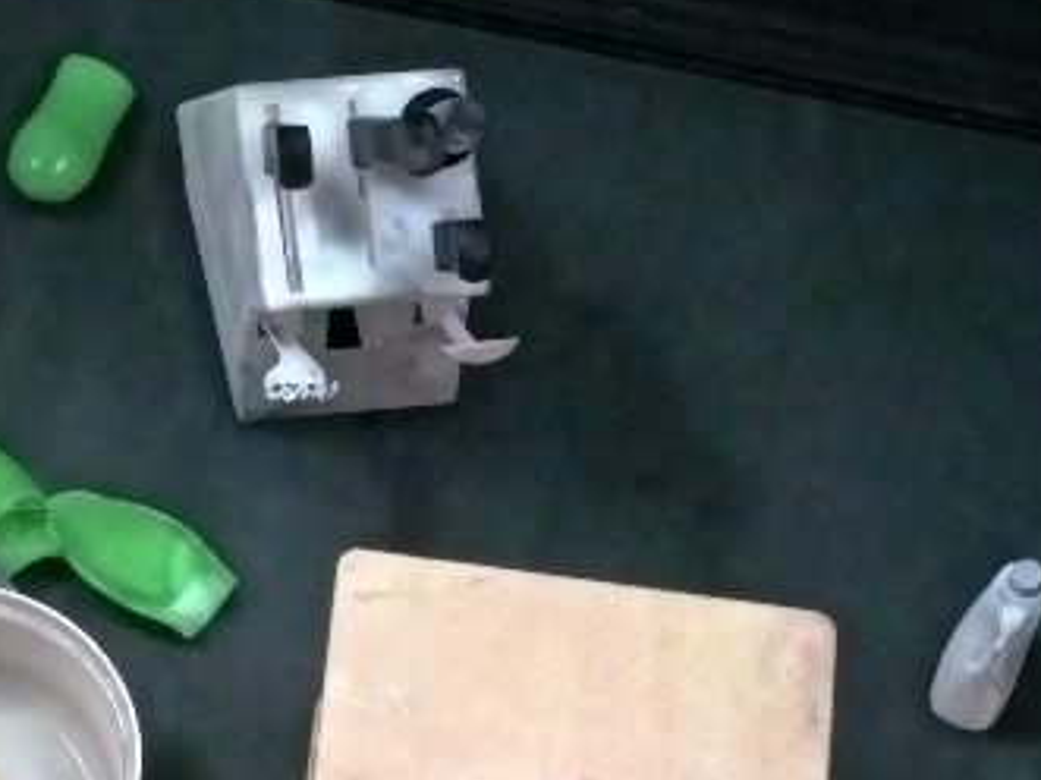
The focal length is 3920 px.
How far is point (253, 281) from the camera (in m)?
1.203
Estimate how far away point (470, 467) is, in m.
1.295
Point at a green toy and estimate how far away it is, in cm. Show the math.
Position in the image: (177, 586)
Edge pixels: (113, 597), (156, 510)
Size in pixels = √((156 − 113)² + (597 − 510)²) = 97 px
Actual size ≈ 3.2 cm
Distance from the camera = focal length × actual size / size in pixels = 3920 × 3.2 / 97 = 129.3 cm
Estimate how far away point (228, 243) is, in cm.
124.1
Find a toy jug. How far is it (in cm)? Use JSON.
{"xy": [963, 668], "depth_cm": 124.8}
